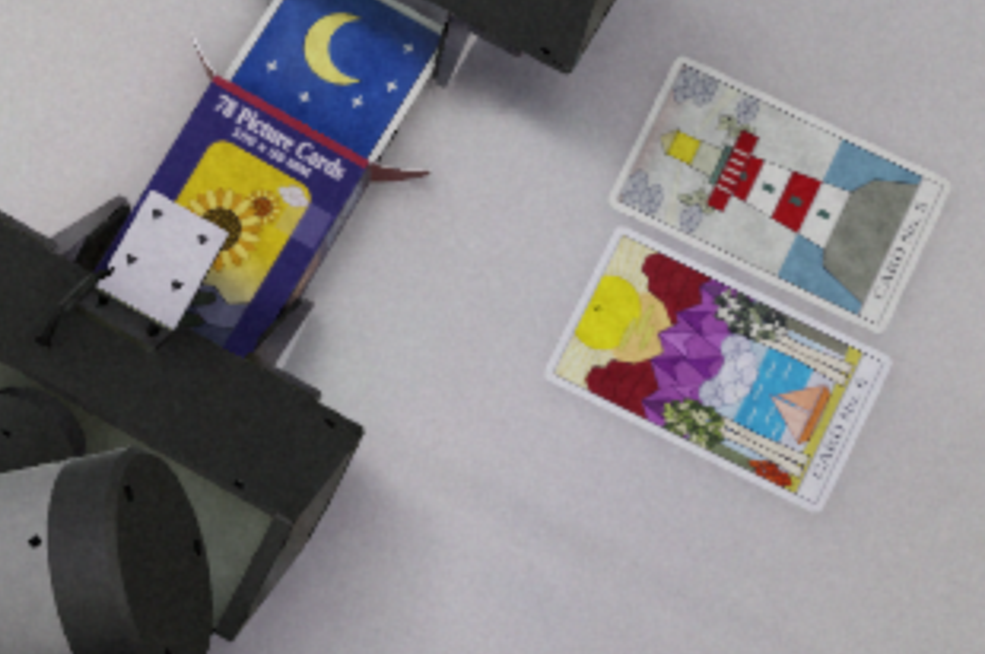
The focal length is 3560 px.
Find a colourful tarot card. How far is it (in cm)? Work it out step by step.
Location: (853, 211)
Opposite edges: (642, 127), (918, 259)
Size in pixels = √((918 - 642)² + (259 - 127)²) = 306 px
True size ≈ 10.1 cm
Distance from the camera = focal length · true size / size in pixels = 3560 · 10.1 / 306 = 117.5 cm
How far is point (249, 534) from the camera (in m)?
1.00
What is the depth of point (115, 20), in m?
1.22
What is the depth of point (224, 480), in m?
1.00
